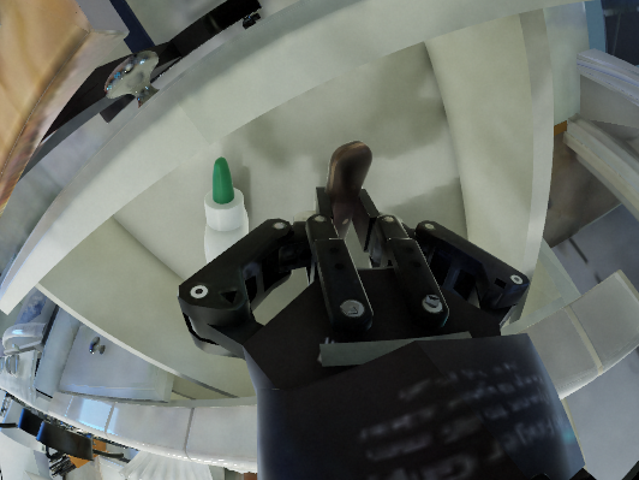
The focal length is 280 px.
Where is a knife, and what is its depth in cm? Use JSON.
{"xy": [350, 178], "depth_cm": 14.1}
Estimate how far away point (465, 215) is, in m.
0.241
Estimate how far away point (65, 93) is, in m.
0.105
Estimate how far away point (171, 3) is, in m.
0.617
